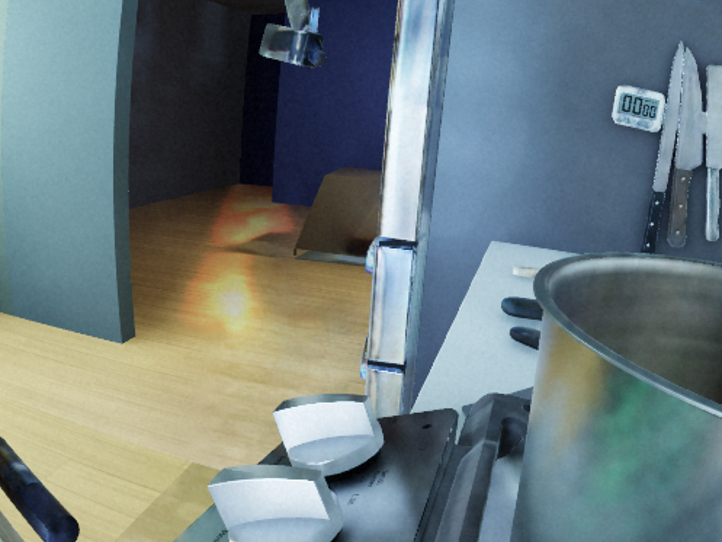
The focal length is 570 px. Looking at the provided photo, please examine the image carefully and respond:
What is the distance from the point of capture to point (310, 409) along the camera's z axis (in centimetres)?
28.6

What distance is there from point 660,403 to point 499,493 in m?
0.211

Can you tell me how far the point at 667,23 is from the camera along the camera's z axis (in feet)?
2.584

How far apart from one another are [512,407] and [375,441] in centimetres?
7.8

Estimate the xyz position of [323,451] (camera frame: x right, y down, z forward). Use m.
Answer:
(-0.020, 0.089, 0.276)

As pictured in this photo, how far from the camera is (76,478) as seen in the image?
5.238 feet

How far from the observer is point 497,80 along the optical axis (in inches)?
35.62

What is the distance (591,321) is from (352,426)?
0.133 m

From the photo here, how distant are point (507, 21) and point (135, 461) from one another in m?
1.665

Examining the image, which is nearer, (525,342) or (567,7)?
(525,342)

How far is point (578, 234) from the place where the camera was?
0.919 metres

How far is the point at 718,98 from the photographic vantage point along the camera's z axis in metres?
0.772

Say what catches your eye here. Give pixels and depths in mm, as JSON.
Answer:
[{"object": "bread knife", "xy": [648, 237], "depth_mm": 857}, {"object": "range knob", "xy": [268, 502], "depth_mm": 222}]

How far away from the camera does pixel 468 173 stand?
0.958m

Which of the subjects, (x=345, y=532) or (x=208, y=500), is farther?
(x=208, y=500)

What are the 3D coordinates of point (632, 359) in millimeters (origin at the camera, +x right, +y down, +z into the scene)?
(115, 37, 222)

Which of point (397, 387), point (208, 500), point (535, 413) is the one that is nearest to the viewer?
point (535, 413)

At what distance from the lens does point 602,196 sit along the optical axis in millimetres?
892
